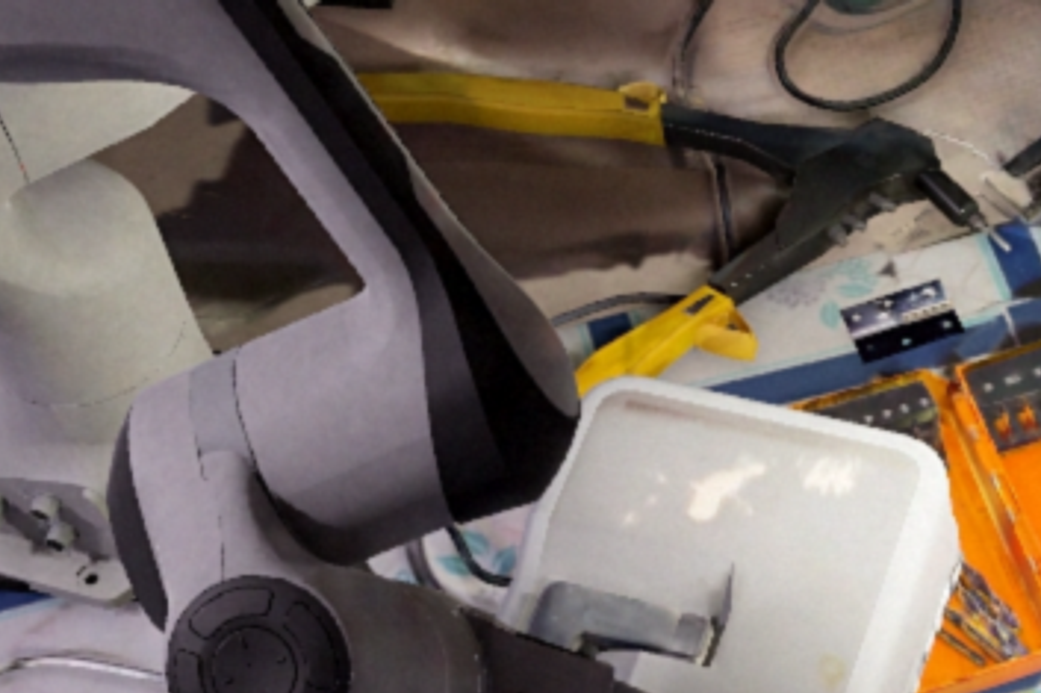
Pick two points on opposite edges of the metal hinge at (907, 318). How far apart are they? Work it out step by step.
Actual size ≈ 6.3 cm
Edge pixels: (852, 337), (951, 304)
Size in the image = √((951 − 852)² + (337 − 304)²) = 104 px
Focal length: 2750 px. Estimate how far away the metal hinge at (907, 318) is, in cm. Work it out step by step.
Depth = focal length × actual size / size in the image = 2750 × 6.3 / 104 = 166.6 cm
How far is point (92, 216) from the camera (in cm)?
139.5
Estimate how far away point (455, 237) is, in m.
1.040
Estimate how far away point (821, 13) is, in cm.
177.8
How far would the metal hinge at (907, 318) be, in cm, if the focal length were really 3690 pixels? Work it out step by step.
Depth = focal length × actual size / size in the image = 3690 × 6.3 / 104 = 223.5 cm
